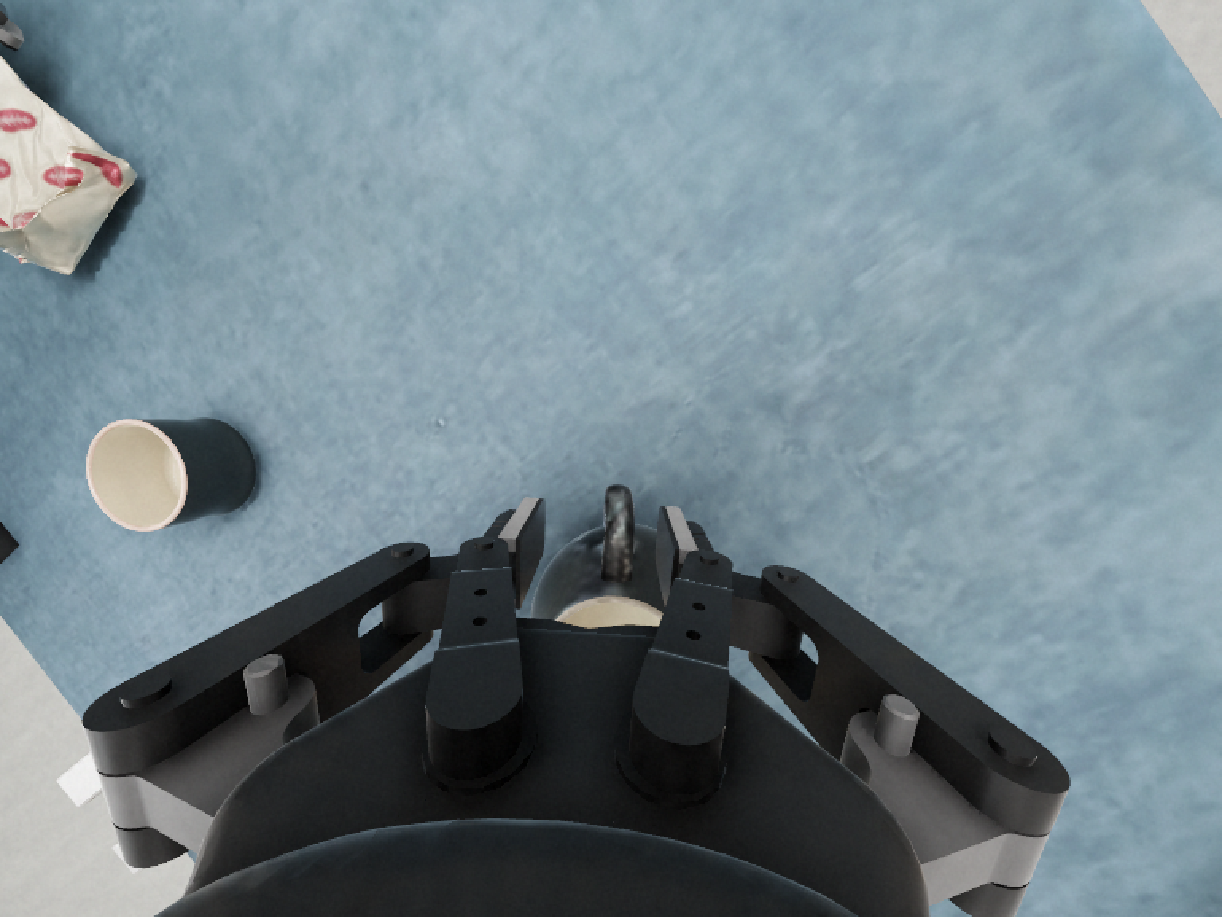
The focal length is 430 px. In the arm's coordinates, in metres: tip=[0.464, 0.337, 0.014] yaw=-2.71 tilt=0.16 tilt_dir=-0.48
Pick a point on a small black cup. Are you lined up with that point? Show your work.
Small black cup: at (128, 460)
Where the gripper would land: (610, 511)
Error right in the image ~ -0.264 m
Error up in the image ~ -0.002 m
Image right, in the arm's axes = (cos(yaw), sin(yaw)) = (cos(-2.71), sin(-2.71)) = (-0.908, -0.418)
Image up, in the arm's axes = (-sin(yaw), cos(yaw)) = (0.418, -0.908)
Move = error right * image right + error up * image up = -0.264 * (-0.908, -0.418) + (-0.002) * (0.418, -0.908) = (0.239, 0.112) m
New position = tip + move = (0.464, 0.337) + (0.239, 0.112) = (0.703, 0.449) m
Length of the move = sqrt(0.239**2 + 0.112**2) = 0.264 m
Lined up (within 0.02 m)? 0.264 >= 0.02, so no
